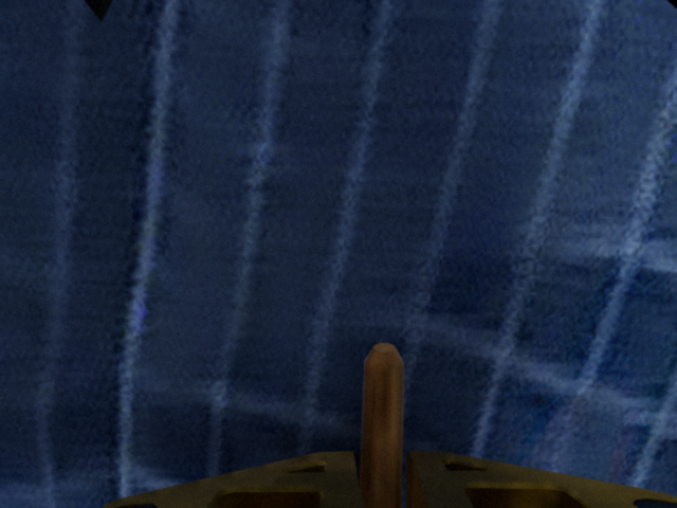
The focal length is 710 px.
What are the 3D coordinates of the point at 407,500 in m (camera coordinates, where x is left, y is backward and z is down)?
(-0.009, -0.096, 0.033)

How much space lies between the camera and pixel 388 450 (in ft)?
0.296

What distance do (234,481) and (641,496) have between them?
0.138 ft

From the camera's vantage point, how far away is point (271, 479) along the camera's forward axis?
78mm

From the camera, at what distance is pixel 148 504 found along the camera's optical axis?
69 millimetres

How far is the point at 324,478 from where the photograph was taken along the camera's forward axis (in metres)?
0.078

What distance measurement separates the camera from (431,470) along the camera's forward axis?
82mm

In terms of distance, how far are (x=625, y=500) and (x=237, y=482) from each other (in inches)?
1.56

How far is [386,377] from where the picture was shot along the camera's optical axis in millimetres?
87

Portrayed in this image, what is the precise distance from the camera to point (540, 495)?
0.075 metres

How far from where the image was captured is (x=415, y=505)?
0.085 meters

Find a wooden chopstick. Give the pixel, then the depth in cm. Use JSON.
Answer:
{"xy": [376, 391], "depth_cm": 8.8}

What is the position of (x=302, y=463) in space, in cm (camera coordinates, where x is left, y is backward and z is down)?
(0.4, -8.6, 2.5)

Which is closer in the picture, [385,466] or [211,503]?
[211,503]
